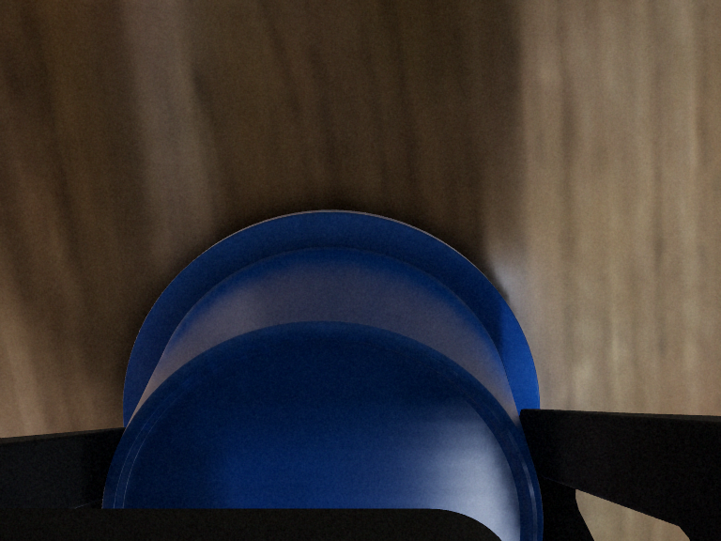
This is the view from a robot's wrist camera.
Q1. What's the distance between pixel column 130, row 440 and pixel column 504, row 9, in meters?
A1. about 0.098 meters

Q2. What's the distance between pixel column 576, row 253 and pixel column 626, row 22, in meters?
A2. about 0.044 meters

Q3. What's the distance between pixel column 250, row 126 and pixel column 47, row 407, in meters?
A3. about 0.071 meters

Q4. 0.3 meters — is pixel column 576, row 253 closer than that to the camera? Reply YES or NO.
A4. YES

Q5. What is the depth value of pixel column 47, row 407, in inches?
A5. about 5.8 inches

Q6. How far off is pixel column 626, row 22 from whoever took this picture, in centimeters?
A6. about 13.4 centimeters

